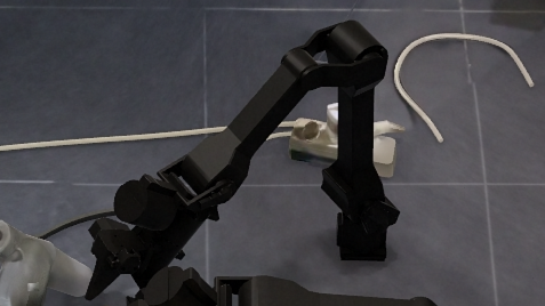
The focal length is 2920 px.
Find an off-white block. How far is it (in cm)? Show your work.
Pixel: (313, 144)
Edge pixels: (311, 161), (317, 121)
Size in the image = sqrt((317 - 311)^2 + (161 - 121)^2) = 40 px
Physical size ≈ 5.9 cm
Depth = focal length * physical size / size in the image = 2920 * 5.9 / 40 = 430.7 cm
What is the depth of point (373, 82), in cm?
381.8
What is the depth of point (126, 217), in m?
3.768
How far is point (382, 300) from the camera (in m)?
3.394
